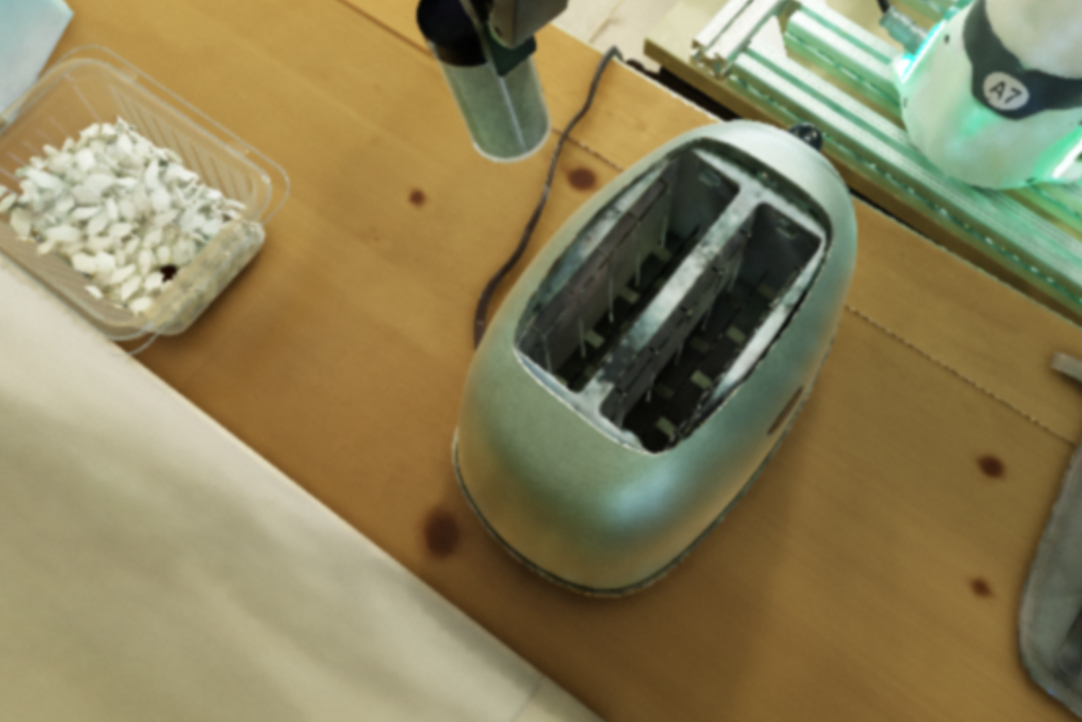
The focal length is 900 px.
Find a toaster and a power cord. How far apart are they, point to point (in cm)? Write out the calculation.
Toaster: at (599, 347), depth ≈ 52.0 cm
Power cord: at (484, 296), depth ≈ 62.1 cm
Offset in the image plane ≈ 8.4 cm
Depth offset = 62.1 − 52.0 = 10.1 cm
Straight-line distance = √(offset in the image plane² + depth offset²) = √(8.4² + 10.1²) = 13.1 cm
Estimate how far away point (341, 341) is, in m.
0.618
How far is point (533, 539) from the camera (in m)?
0.471
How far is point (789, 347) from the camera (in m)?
0.437
